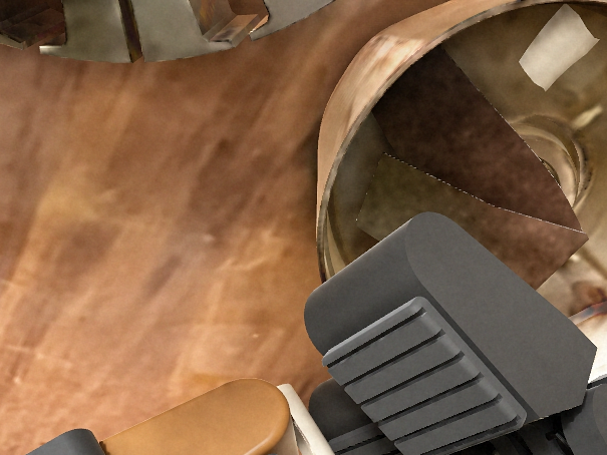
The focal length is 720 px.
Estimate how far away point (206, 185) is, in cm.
17.5
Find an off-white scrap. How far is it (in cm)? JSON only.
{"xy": [546, 59], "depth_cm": 16.1}
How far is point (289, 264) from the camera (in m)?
0.193
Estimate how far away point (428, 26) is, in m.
0.139
